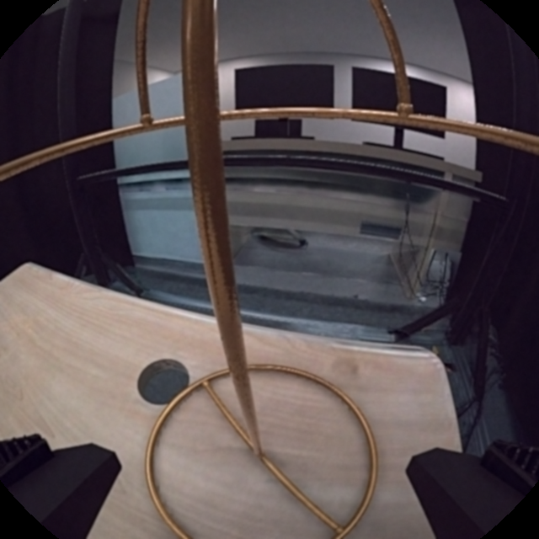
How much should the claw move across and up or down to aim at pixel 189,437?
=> Left by 5.4 cm; down by 6.8 cm.
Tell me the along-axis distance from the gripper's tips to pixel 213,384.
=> Around 10.5 cm.
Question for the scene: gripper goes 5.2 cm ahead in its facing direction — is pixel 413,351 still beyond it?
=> Yep.
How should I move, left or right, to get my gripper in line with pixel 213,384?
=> Left.
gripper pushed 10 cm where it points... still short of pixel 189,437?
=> Nope.
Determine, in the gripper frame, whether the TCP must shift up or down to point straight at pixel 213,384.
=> Down.
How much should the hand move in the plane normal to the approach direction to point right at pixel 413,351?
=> Right by 14.2 cm; down by 3.4 cm.
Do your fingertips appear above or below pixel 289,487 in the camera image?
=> Above.
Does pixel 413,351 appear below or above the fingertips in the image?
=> Above.
